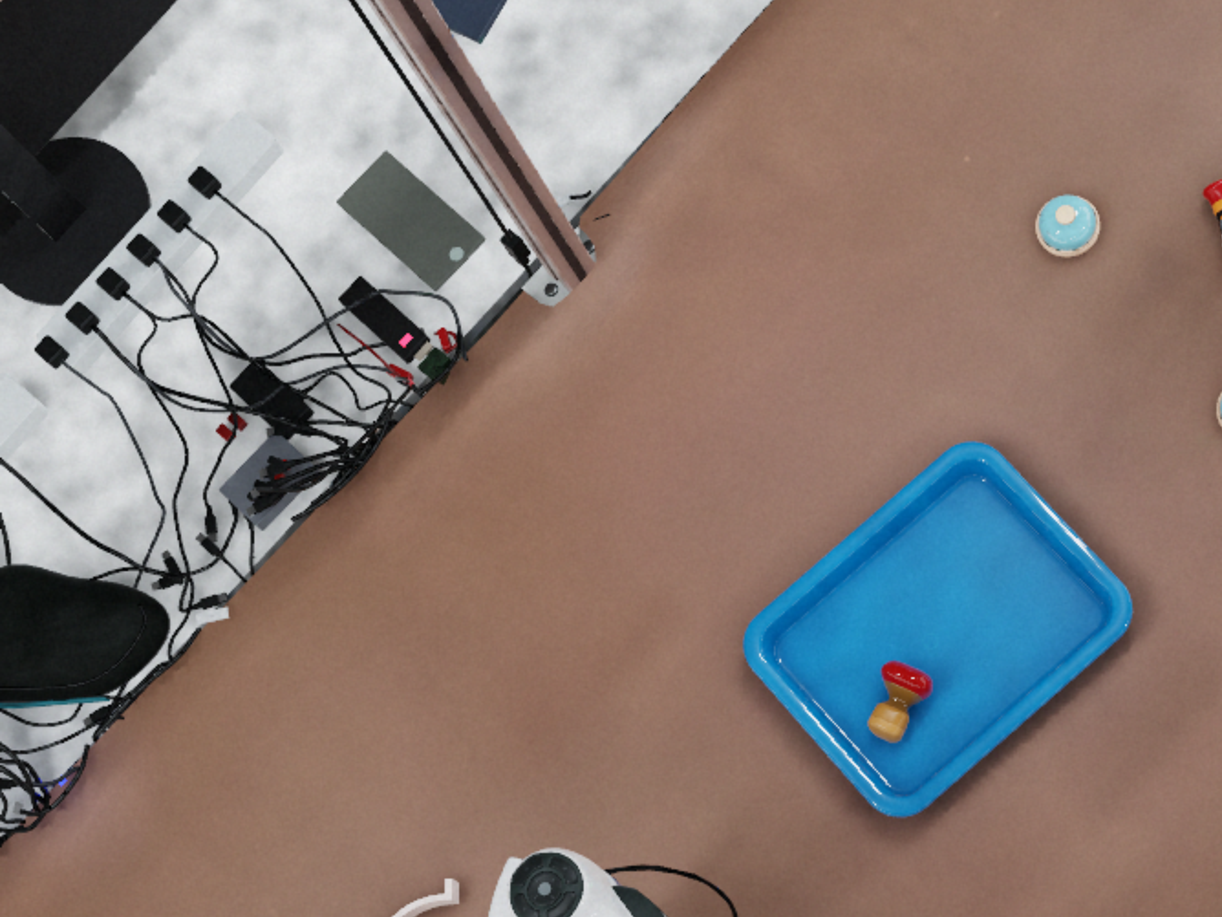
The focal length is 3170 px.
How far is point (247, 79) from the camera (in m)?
3.572
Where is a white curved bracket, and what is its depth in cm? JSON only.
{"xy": [441, 899], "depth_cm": 322.1}
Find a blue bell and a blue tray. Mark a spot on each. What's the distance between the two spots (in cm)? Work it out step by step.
Blue bell: pixel (1072, 218), depth ≈ 329.4 cm
Blue tray: pixel (1032, 597), depth ≈ 322.4 cm
Gap across the image ≈ 39.4 cm
Depth gap = 329.4 - 322.4 = 7.0 cm
Total distance = sqrt(gap across the image^2 + depth gap^2) = sqrt(39.4^2 + 7.0^2) = 40.0 cm
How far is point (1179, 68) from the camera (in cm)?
336.2
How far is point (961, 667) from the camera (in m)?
3.217
